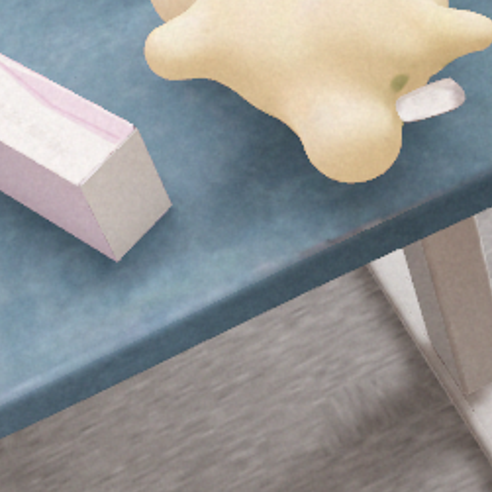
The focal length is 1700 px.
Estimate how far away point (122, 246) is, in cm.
89.0
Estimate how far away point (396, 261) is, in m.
1.719
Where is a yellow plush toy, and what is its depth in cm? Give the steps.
Location: (308, 12)
Opposite edges: (145, 50), (482, 50)
Apparent size = 482 - 145 = 337 px
Actual size ≈ 16.0 cm
Depth = focal length · actual size / apparent size = 1700 · 16.0 / 337 = 80.7 cm
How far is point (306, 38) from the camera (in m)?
0.808
